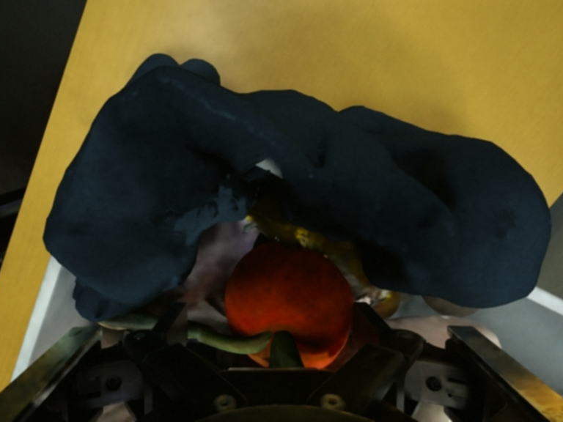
- Depth to the round red produce at pixel (294, 294), please. Use centimeters.
= 15.2
- Which is farther from the spot the photo was taken from, the dark navy cloth at pixel (146, 135) or pixel (519, 41)?
= pixel (519, 41)
- How far from the round red produce at pixel (294, 294) is the dark navy cloth at pixel (146, 135), in centimeters?
= 9.7
- How far is pixel (460, 177) from where the picture was taken, in centimeters?
= 14.4
- Looking at this photo, is pixel (399, 394) or pixel (226, 82) farther from where the picture was taken?
= pixel (226, 82)
- Taking depth into account, what's the distance between pixel (213, 4) and pixel (519, 41), in centimeters?
= 25.3
